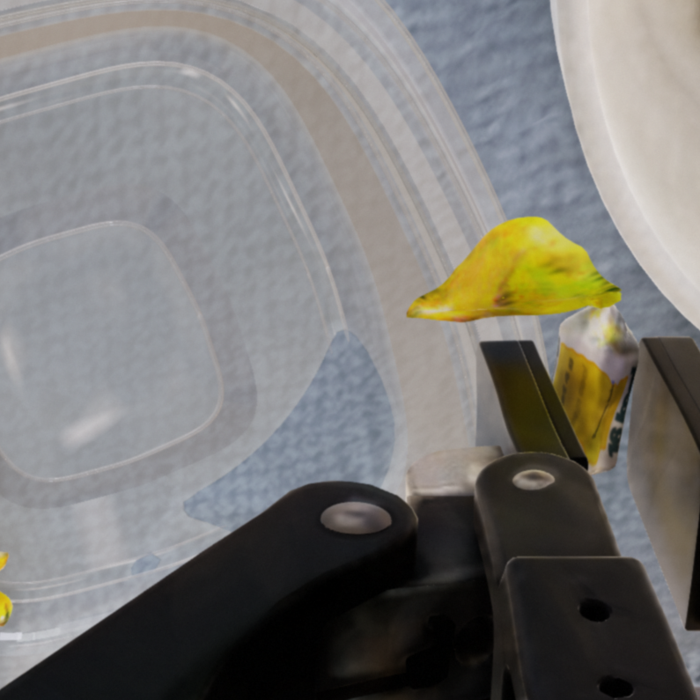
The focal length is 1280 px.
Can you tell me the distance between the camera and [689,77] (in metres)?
0.263

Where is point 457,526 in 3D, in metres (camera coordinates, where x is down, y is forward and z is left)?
(0.018, 0.129, -0.011)

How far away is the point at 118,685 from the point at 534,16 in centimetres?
19.9

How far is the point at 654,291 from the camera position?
289 mm

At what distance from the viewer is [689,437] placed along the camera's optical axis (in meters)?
0.143

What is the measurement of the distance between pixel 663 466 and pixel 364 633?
52mm

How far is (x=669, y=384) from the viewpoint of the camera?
0.153m

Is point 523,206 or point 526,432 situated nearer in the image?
point 526,432

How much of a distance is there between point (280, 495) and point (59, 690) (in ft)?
0.655

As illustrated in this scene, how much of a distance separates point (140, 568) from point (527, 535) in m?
0.201

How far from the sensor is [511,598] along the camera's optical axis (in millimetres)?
99

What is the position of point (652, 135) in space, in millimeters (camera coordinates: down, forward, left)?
(-41, 252, -59)

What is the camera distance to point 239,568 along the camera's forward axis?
113 mm

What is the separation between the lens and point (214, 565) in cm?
11.3

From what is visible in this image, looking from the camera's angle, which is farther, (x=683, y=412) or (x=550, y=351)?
(x=550, y=351)

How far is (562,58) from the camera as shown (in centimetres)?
19.2

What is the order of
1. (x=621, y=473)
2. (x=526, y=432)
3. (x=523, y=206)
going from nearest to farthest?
(x=526, y=432), (x=523, y=206), (x=621, y=473)

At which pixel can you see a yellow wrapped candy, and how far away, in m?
[497,268], 0.159 m
